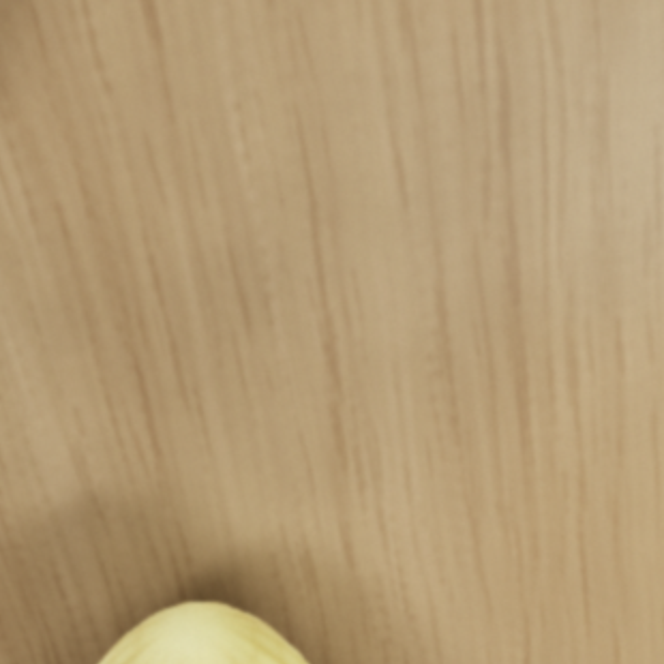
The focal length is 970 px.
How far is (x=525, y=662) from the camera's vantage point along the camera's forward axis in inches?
4.43

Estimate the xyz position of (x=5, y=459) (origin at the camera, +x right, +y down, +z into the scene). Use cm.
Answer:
(-3.4, 1.3, 9.9)

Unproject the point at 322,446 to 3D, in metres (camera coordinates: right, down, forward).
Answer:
(-0.001, 0.011, 0.099)

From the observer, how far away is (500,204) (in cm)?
8.8

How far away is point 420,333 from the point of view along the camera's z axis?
0.09 m

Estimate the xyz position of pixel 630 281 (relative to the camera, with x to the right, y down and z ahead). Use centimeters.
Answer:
(2.8, -0.5, 9.2)

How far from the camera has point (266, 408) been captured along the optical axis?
0.10 m

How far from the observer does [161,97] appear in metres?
0.08

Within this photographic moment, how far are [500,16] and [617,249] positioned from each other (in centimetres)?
2.5

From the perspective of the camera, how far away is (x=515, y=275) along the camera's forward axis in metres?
0.09

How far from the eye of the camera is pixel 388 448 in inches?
3.91

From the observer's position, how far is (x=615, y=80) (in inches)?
3.27

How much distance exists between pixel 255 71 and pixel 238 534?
4.9 cm

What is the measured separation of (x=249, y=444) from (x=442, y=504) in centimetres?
2.1

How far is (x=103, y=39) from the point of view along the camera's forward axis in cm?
8.0

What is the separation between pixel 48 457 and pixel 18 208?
1.06 inches
